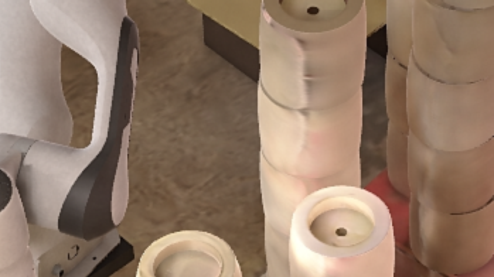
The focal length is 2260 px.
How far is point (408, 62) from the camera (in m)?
3.214
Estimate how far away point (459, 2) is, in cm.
290.4
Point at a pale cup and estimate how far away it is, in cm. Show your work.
Location: (326, 252)
Endpoints: (289, 254), (394, 254)
Apparent size = 394 - 289 = 105 px
True size ~ 13.4 cm
Distance = focal length * true size / apparent size = 2260 * 13.4 / 105 = 288.4 cm
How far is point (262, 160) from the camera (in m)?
2.986
